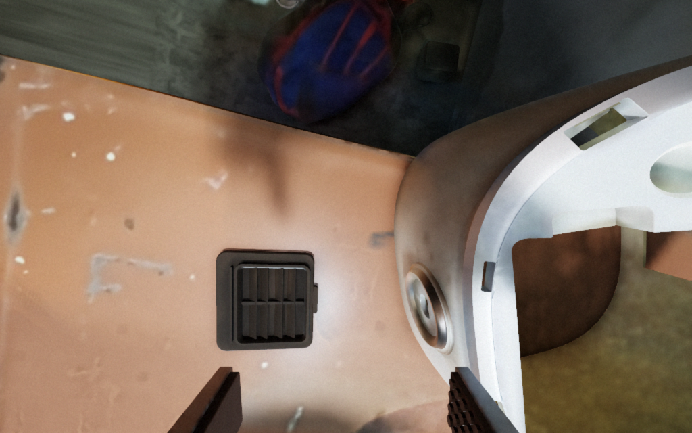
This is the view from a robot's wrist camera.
The lateral shift required before the jaws line up with the dark vent grille is 54 millimeters to the left.
The in-plane displacement between the gripper axis and the spot at pixel (284, 164) amounts to 44 millimeters to the left and 90 millimeters up.
Relative to the gripper, the spot at pixel (617, 323) is on the right.
The lateral offset of the spot at pixel (36, 253) from the gripper fingertips is 211 millimeters to the left.
